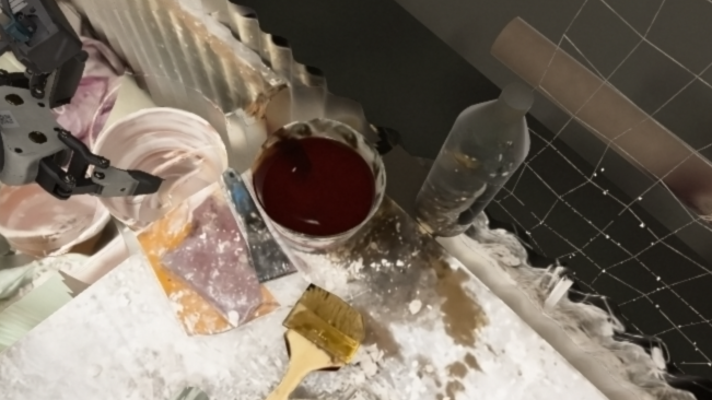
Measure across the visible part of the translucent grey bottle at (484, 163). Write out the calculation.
True size ≈ 8.5 cm
Edges: (448, 135), (506, 181)
Apparent size = √((506 - 448)² + (181 - 135)²) = 74 px
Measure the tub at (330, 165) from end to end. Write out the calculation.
True size ≈ 17.1 cm
Edges: (272, 134), (363, 225)
Apparent size = √((363 - 272)² + (225 - 134)²) = 129 px
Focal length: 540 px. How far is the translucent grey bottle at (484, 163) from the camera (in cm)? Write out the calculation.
Distance = focal length · true size / apparent size = 540 · 8.5 / 74 = 62.0 cm
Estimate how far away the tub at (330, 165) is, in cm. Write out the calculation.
Distance = focal length · true size / apparent size = 540 · 17.1 / 129 = 71.6 cm
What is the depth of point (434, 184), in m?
0.69
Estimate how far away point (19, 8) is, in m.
0.35
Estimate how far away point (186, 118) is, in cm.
106.5
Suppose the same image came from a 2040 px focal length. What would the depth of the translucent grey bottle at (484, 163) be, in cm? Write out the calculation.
Distance = focal length · true size / apparent size = 2040 · 8.5 / 74 = 234.3 cm
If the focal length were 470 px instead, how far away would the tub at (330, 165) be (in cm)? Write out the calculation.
Distance = focal length · true size / apparent size = 470 · 17.1 / 129 = 62.3 cm
